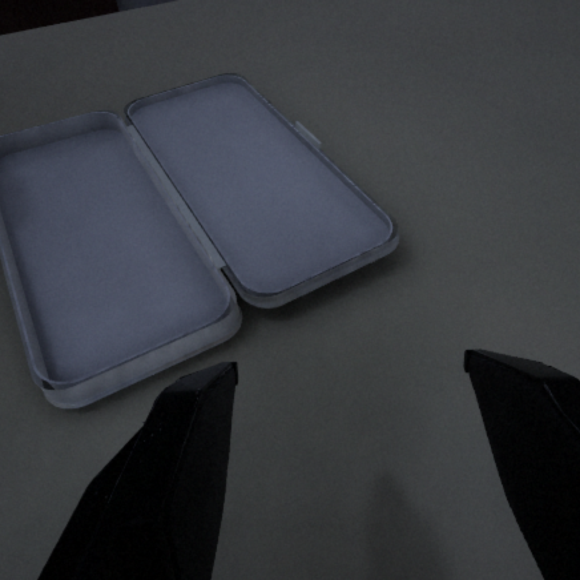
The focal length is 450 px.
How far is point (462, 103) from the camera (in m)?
0.346
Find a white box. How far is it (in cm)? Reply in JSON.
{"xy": [91, 241], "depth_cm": 24.4}
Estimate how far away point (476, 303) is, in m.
0.221
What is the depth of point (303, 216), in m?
0.245
